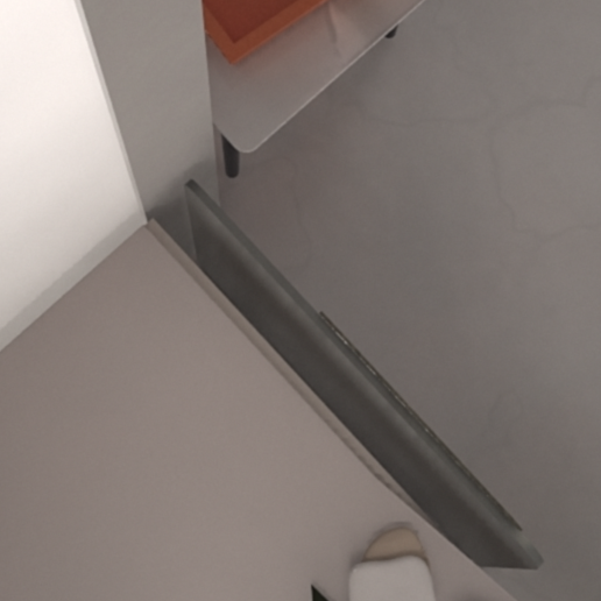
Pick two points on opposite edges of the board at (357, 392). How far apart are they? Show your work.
Real span: about 79.1 cm
Endpoints: (187, 208), (520, 569)
Apparent span = sqrt((520 - 187)^2 + (569 - 208)^2) = 491 px
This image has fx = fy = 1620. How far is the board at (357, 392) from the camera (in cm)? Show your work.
Distance = focal length * real span / apparent span = 1620 * 79.1 / 491 = 261.0 cm
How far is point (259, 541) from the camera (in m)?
2.418
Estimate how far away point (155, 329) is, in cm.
249.5
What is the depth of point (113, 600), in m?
2.400
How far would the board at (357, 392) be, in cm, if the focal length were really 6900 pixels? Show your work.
Distance = focal length * real span / apparent span = 6900 * 79.1 / 491 = 1111.6 cm
